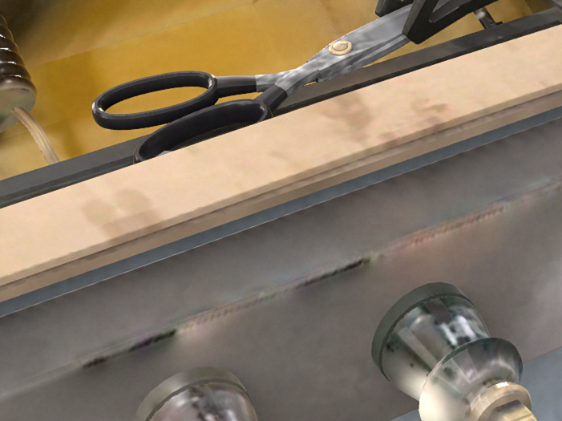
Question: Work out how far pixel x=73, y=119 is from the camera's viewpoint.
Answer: 1177mm.

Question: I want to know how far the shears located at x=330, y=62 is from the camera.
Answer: 983mm from the camera.

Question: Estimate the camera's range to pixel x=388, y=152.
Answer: Estimated at 757mm.

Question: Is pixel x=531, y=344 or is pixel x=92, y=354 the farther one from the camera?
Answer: I think pixel x=531, y=344.

